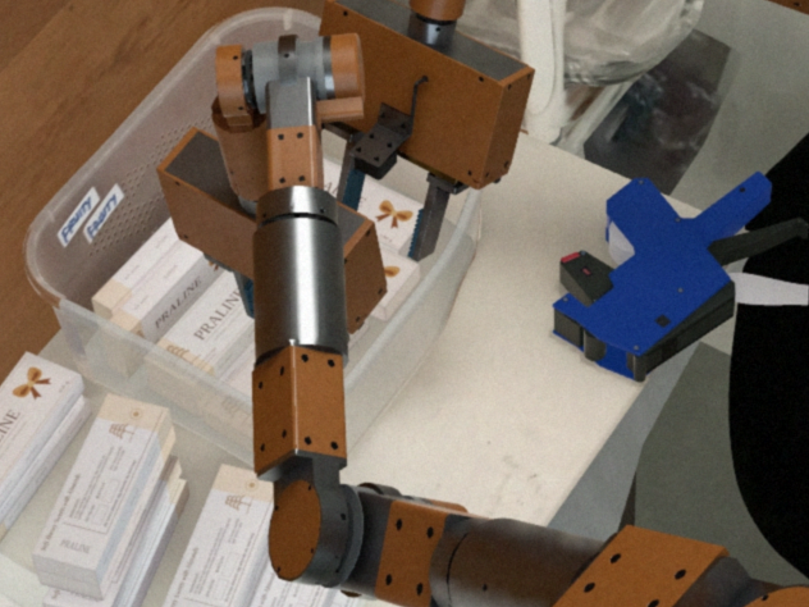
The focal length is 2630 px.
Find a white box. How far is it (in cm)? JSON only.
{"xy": [91, 493], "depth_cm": 198.0}
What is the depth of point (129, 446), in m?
2.004
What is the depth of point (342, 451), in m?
1.566
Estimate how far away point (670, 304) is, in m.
2.103
